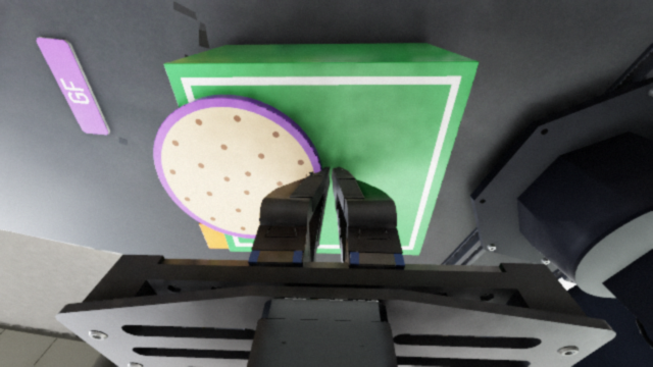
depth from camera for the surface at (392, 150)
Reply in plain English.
The estimated depth of the surface at (392, 150) from the camera is 0.155 metres.
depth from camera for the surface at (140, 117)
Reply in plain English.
The estimated depth of the surface at (140, 117) from the camera is 0.243 metres.
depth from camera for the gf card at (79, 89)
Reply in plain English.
The estimated depth of the gf card at (79, 89) from the camera is 0.225 metres.
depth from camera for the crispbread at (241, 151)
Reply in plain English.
The estimated depth of the crispbread at (241, 151) from the camera is 0.151 metres.
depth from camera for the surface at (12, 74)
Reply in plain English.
The estimated depth of the surface at (12, 74) from the camera is 0.224 metres.
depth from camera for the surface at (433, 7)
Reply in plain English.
The estimated depth of the surface at (433, 7) from the camera is 0.185 metres.
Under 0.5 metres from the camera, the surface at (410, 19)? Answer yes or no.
yes
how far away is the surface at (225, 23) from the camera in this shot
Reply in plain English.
From where the picture was taken, the surface at (225, 23) is about 0.196 metres away.
